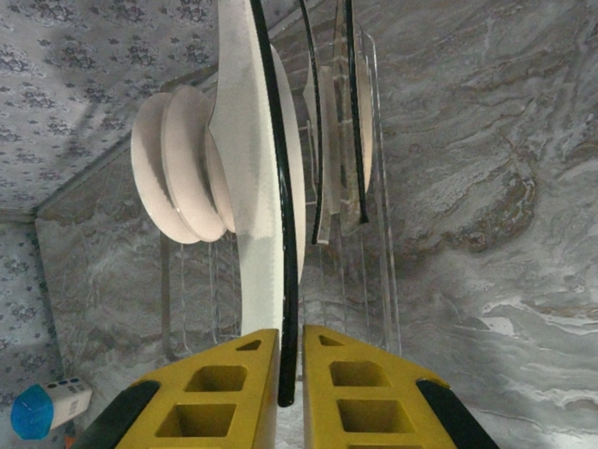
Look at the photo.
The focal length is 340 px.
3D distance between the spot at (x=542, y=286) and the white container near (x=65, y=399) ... 33 in
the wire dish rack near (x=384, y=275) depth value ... 14 in
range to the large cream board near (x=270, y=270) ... 8 in
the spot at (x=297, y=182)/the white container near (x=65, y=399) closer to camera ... the spot at (x=297, y=182)
